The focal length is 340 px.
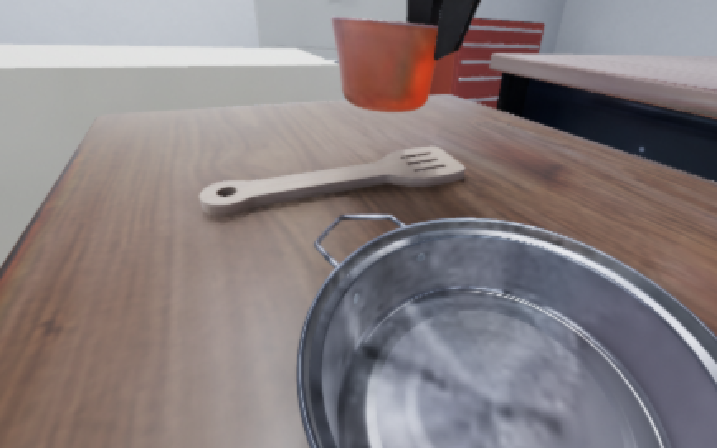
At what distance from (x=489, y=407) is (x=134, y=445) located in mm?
88

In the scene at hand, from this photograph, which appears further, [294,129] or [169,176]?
[294,129]

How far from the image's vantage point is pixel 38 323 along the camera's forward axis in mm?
132

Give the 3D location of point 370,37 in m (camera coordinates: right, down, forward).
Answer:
(0.007, -0.086, 0.151)

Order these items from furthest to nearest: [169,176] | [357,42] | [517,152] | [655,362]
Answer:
[517,152]
[169,176]
[357,42]
[655,362]

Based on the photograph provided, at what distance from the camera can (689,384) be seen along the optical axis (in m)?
0.076

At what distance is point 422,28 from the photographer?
0.148 metres

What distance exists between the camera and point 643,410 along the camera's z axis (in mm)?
88

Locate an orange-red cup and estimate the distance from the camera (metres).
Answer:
(392, 65), 0.157 metres

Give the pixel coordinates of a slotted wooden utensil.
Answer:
(422, 167)

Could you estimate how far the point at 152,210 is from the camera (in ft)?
0.632

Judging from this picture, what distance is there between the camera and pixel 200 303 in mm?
136

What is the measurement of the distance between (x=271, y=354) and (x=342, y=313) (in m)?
0.030

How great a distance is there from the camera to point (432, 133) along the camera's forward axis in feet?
1.005

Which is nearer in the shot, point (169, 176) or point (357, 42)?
point (357, 42)

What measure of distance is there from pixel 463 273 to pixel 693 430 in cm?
7.3

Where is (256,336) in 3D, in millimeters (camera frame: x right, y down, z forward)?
(-30, 35, 122)

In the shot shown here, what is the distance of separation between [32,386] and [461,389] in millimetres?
116

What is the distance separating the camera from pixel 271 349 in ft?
0.384
